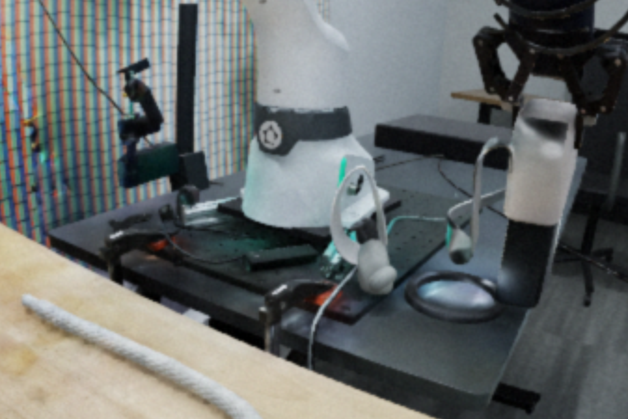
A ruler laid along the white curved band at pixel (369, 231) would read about 12.2 cm.
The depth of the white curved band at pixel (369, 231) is 58.3 cm.
